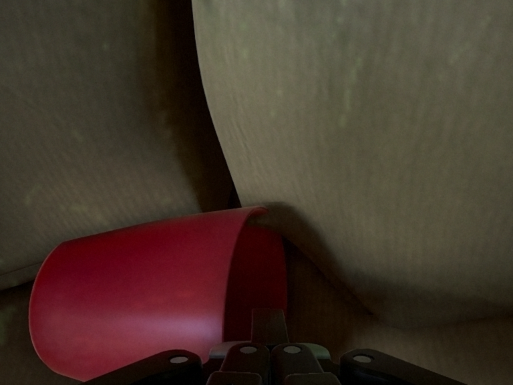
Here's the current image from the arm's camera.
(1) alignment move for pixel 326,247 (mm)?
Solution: Right: 25mm, up: 29mm.
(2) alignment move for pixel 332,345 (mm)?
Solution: Right: 30mm, down: 18mm.
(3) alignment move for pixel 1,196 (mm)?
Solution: Left: 105mm, up: 51mm.
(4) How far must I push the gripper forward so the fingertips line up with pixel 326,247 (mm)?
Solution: 21mm.
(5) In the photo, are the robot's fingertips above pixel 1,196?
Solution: No.
